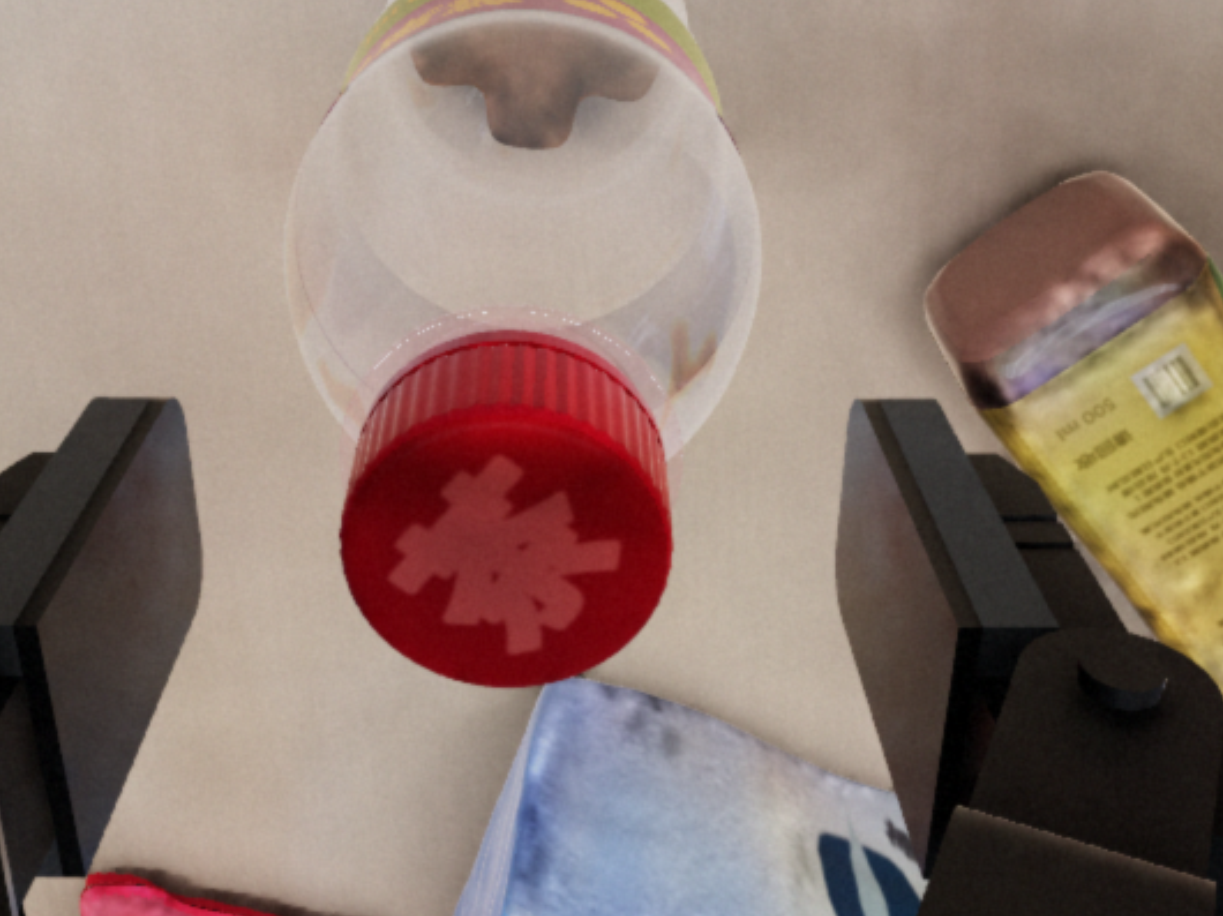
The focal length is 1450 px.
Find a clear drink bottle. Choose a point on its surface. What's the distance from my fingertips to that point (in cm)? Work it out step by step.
Where the fingertips would meet: at (516, 499), depth ≈ 13.1 cm
Clear drink bottle: at (492, 88), depth ≈ 16.2 cm
Forward = object depth − fingertip depth = 16.2 − 13.1 = 3.1 cm
Right of the fingertips ≈ -0.4 cm
Down from the fingertips ≈ -4.3 cm
Distance = √(forward² + right² + down²) = √(3.1² + (-0.4)² + (-4.3)²) = 5.3 cm
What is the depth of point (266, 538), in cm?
40.0
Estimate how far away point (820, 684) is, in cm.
42.2
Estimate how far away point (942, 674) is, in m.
0.099
